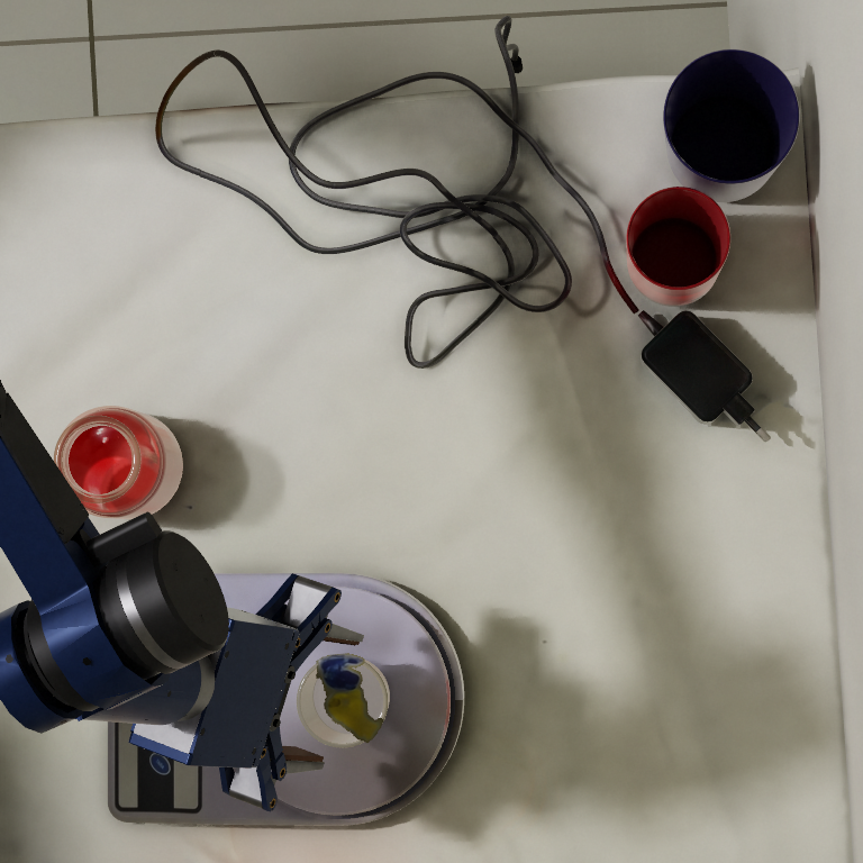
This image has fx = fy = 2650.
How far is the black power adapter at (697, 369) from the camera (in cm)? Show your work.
Real size: about 11.7 cm
Edge pixels: (640, 312), (768, 440)
Size in the image = sqrt((768 - 640)^2 + (440 - 312)^2) = 181 px
Depth = focal length * real size / size in the image = 2650 * 11.7 / 181 = 171.3 cm
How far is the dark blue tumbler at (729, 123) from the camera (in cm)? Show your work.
Real size: about 8.0 cm
Edge pixels: (667, 93), (788, 153)
Size in the image = sqrt((788 - 667)^2 + (153 - 93)^2) = 135 px
Depth = focal length * real size / size in the image = 2650 * 8.0 / 135 = 157.0 cm
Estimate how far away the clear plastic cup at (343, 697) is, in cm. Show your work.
Real size: about 5.7 cm
Edge pixels: (321, 742), (363, 658)
Size in the image = sqrt((363 - 321)^2 + (742 - 658)^2) = 94 px
Depth = focal length * real size / size in the image = 2650 * 5.7 / 94 = 160.7 cm
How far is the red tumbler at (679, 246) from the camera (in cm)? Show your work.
Real size: about 6.1 cm
Edge pixels: (626, 246), (730, 246)
Size in the image = 730 - 626 = 104 px
Depth = focal length * real size / size in the image = 2650 * 6.1 / 104 = 155.4 cm
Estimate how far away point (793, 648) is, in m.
1.686
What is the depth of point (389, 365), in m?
1.711
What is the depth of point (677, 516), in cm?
169.4
